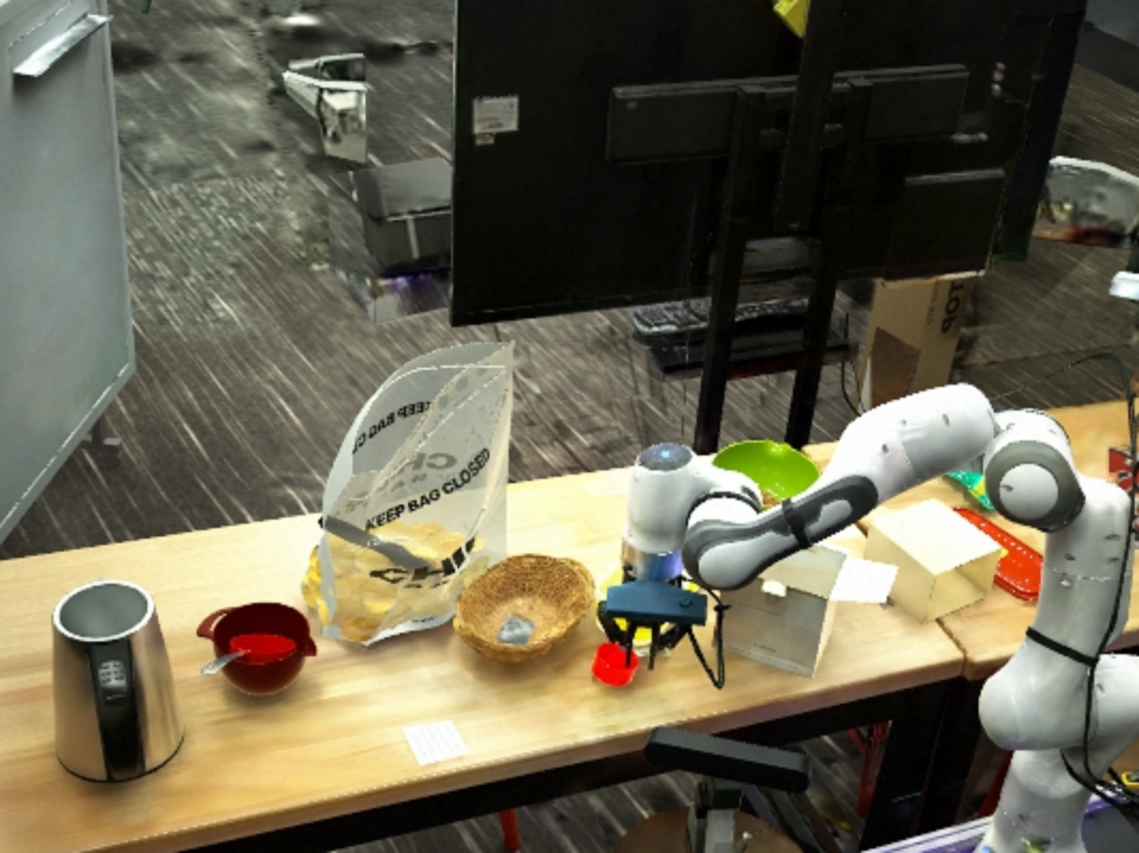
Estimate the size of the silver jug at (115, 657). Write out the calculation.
Real size ≈ 24.8 cm
Opposite edges: (113, 579), (120, 782)
Size in pixels = √((120 - 113)² + (782 - 579)²) = 203 px
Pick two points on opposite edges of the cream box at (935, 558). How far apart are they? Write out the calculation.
Real size ≈ 17.5 cm
Opposite edges: (913, 506), (957, 609)
Size in pixels = √((957 - 913)² + (609 - 506)²) = 112 px
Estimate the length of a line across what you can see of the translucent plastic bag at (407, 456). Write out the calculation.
Real size ≈ 39.3 cm
Opposite edges: (402, 632), (410, 361)
Size in pixels = √((410 - 402)² + (632 - 361)²) = 271 px
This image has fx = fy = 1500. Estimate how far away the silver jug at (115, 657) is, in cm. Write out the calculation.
Depth = focal length · real size / size in pixels = 1500 · 24.8 / 203 = 183.3 cm
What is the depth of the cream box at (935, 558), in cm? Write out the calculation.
Depth = focal length · real size / size in pixels = 1500 · 17.5 / 112 = 234.4 cm
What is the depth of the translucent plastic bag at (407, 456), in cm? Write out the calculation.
Depth = focal length · real size / size in pixels = 1500 · 39.3 / 271 = 217.5 cm
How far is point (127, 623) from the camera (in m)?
1.80
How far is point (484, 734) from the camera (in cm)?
201.0
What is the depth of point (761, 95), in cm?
312.4
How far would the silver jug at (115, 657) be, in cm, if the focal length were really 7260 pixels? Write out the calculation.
Depth = focal length · real size / size in pixels = 7260 · 24.8 / 203 = 886.9 cm
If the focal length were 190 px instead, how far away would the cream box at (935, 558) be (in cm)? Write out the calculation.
Depth = focal length · real size / size in pixels = 190 · 17.5 / 112 = 29.7 cm
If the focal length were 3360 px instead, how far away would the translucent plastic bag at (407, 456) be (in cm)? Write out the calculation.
Depth = focal length · real size / size in pixels = 3360 · 39.3 / 271 = 487.3 cm
